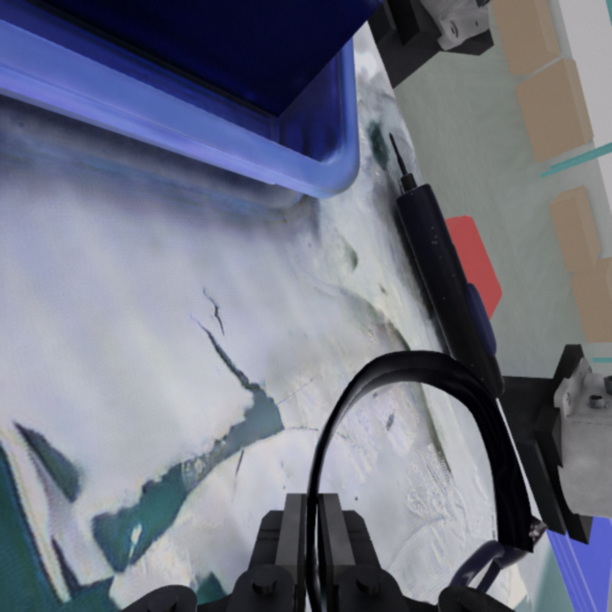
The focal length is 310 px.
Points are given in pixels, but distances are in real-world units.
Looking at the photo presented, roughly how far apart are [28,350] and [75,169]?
0.233 feet

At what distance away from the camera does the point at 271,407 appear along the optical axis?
6.37 inches

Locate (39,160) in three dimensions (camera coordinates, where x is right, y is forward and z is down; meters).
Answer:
(-0.100, 0.116, -0.055)

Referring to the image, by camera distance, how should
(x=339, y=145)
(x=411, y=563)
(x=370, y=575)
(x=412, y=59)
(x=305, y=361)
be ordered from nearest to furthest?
1. (x=370, y=575)
2. (x=339, y=145)
3. (x=305, y=361)
4. (x=411, y=563)
5. (x=412, y=59)

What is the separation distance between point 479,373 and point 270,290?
191 millimetres

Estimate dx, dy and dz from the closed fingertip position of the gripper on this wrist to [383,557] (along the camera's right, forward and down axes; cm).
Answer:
(4.7, 10.0, 8.8)

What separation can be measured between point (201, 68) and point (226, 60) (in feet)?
0.043

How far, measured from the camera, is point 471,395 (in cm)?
19.4

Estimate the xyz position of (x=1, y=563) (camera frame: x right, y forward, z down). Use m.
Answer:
(-0.096, 0.098, 0.082)

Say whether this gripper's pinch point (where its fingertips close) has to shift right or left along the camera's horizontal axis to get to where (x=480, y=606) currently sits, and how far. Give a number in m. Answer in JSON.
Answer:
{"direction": "right", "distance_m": 0.029}

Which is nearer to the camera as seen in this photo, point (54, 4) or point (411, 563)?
point (54, 4)

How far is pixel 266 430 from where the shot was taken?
159 mm

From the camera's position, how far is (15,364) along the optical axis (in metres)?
0.105

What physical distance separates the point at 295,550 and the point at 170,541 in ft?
0.274

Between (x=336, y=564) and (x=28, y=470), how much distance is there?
0.106 metres

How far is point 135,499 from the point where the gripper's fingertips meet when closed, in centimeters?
7.3

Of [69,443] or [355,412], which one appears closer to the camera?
[69,443]

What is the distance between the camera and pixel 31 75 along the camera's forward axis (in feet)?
0.258

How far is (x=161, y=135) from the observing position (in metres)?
0.100

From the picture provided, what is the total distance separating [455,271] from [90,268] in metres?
0.230

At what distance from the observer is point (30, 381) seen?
0.107 meters

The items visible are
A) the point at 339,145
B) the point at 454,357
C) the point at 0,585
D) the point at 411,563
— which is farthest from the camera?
the point at 454,357

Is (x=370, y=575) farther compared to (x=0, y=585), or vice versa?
(x=0, y=585)

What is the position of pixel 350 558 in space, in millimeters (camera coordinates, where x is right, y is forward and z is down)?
(10, 72, 58)

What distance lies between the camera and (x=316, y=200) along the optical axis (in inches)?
7.82

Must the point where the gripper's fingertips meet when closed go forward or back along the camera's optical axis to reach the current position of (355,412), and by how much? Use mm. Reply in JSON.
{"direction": "forward", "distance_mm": 100}

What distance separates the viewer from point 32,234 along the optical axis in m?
0.112
